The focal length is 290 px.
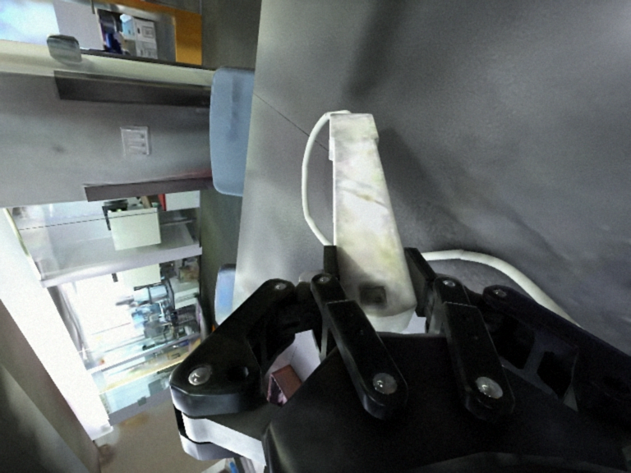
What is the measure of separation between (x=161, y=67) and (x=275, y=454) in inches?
81.86

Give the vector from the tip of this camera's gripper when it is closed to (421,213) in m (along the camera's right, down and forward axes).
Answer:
(0.092, -0.040, 0.164)

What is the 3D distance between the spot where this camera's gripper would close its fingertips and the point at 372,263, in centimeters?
1.4

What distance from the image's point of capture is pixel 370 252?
0.163 meters

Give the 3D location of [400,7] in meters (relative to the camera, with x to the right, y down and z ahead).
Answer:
(0.091, -0.245, 0.308)

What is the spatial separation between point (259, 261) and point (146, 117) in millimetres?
1197

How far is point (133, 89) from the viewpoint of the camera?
134.7 centimetres

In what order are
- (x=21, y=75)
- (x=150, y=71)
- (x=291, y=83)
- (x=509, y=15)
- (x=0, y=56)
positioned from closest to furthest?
(x=509, y=15), (x=291, y=83), (x=21, y=75), (x=0, y=56), (x=150, y=71)

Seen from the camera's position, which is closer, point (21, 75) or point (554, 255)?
point (554, 255)

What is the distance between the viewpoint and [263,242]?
27.74 inches

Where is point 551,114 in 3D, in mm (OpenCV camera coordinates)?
(185, -95, 225)

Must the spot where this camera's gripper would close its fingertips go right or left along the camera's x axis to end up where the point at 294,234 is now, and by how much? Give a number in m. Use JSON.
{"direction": "left", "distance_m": 0.073}

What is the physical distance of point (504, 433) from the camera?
6.6 cm

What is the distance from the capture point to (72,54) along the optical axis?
4.428 feet

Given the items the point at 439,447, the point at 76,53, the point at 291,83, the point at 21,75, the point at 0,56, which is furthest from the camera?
the point at 76,53

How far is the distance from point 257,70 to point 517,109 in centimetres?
49.0

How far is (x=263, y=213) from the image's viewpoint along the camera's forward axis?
2.213ft

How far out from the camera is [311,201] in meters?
0.508

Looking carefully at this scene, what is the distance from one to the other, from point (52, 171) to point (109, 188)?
0.774 feet

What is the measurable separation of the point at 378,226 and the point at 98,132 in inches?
66.33

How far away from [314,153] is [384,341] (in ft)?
1.378

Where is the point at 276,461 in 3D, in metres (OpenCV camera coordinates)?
(-0.008, 0.048, 0.061)

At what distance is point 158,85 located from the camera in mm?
1412

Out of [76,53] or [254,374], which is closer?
[254,374]

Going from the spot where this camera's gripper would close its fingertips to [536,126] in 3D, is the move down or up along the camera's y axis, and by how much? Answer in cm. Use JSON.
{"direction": "up", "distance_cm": 10.4}

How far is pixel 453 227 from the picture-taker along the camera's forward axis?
1.006 ft
